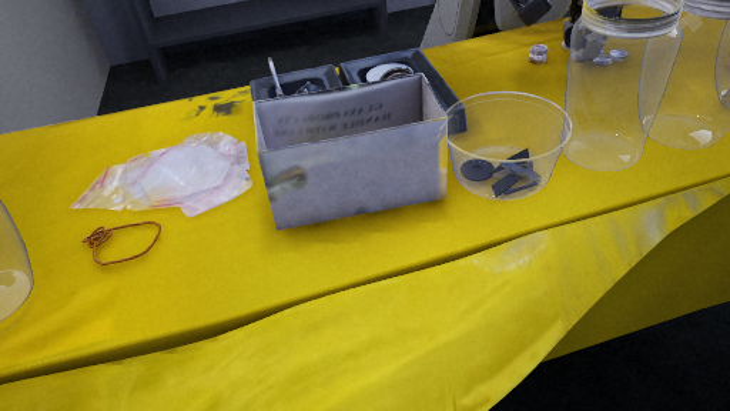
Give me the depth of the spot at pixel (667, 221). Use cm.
~56.5 cm
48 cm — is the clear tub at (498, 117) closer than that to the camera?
no
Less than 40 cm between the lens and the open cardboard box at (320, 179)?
no
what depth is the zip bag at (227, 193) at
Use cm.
~63.9 cm
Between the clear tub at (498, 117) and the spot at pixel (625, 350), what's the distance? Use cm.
~92.6 cm
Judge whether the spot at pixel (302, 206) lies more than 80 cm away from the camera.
no
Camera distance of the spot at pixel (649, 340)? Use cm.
~132.3 cm
